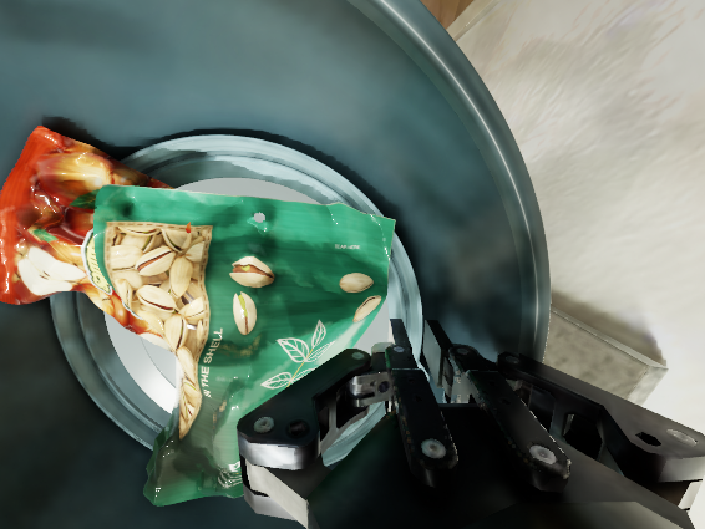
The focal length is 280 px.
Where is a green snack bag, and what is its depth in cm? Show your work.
Position in the image: (329, 276)
Opposite edges: (222, 495), (246, 195)
Span in pixels = sqrt((246 - 222)^2 + (495 - 195)^2) = 301 px
Physical span ≈ 16.3 cm
Distance = focal length * physical span / span in pixels = 280 * 16.3 / 301 = 15.2 cm
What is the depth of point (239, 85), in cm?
12.1
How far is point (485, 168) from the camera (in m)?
0.10
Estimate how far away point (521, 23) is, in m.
0.38
